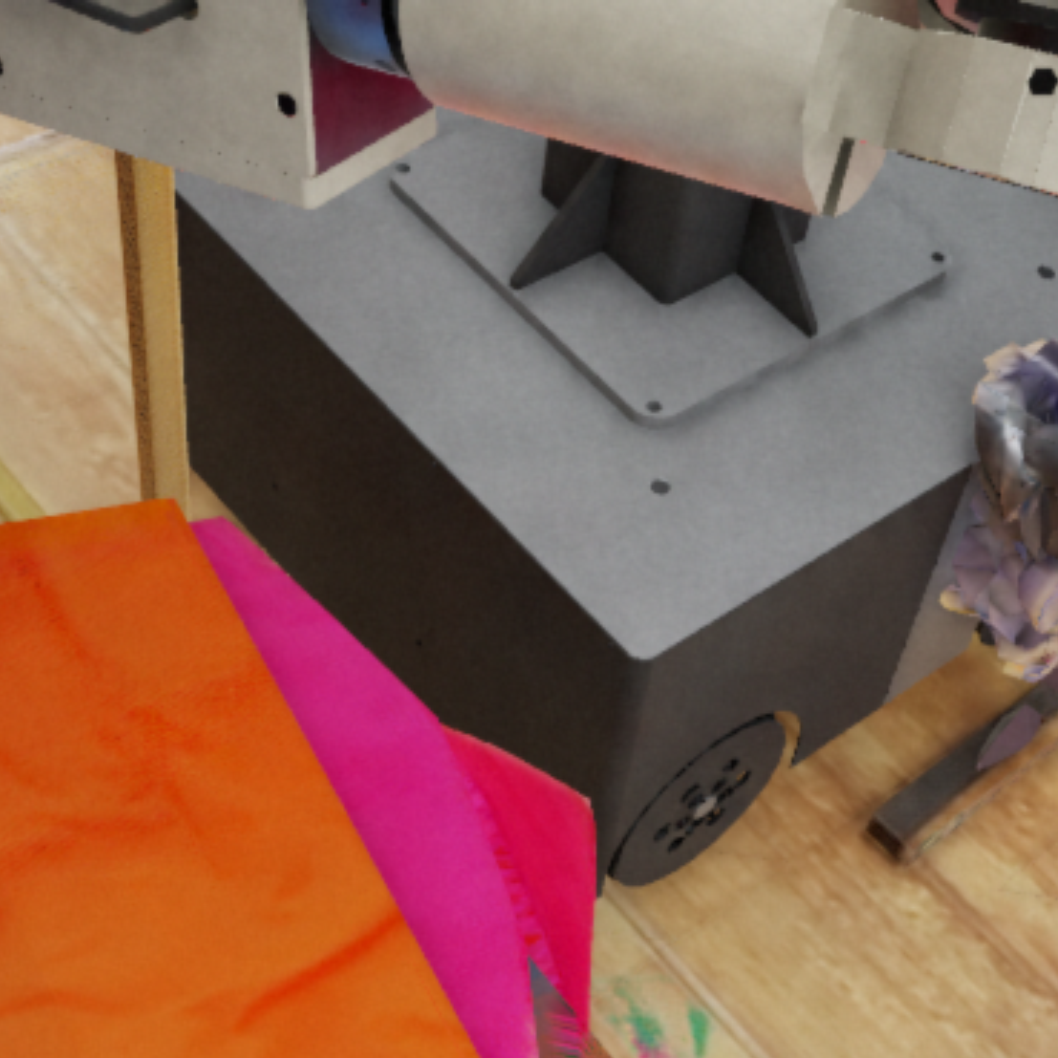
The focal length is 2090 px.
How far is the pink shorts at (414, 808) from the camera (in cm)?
73.2
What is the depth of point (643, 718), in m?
1.114
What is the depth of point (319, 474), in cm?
125.4
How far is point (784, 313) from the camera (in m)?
1.237
